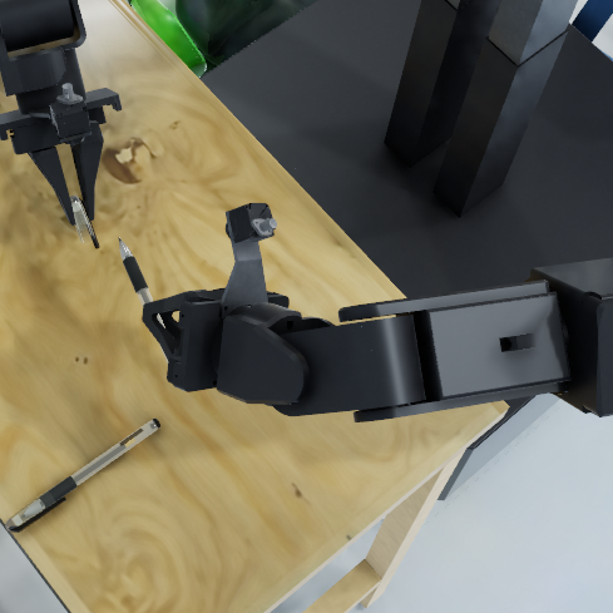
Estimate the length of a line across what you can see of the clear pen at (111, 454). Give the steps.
Actual size ≈ 10.5 cm
Opposite edges: (52, 495), (159, 421)
Size in the image = √((159 − 52)² + (495 − 421)²) = 130 px
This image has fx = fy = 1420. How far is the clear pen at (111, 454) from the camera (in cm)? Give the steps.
Distance = focal length × actual size / size in the image = 1420 × 10.5 / 130 = 114.7 cm
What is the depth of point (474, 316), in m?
0.963
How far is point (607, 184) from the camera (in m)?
1.874
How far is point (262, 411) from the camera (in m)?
1.206
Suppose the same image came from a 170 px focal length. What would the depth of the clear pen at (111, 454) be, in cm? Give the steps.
Distance = focal length × actual size / size in the image = 170 × 10.5 / 130 = 13.7 cm
